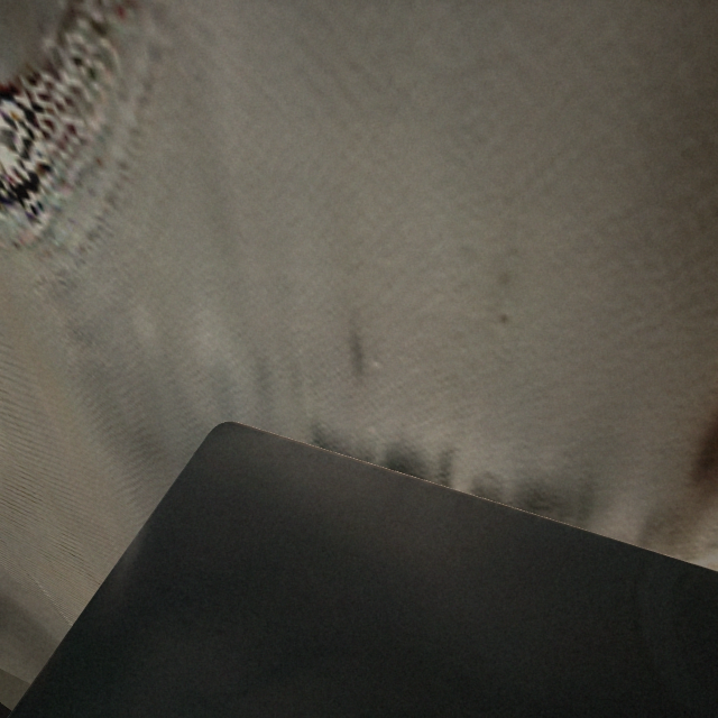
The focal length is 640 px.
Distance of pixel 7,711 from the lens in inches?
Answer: 25.6 inches
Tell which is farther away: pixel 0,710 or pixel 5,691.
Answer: Pixel 5,691
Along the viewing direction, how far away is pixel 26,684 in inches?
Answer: 30.4 inches
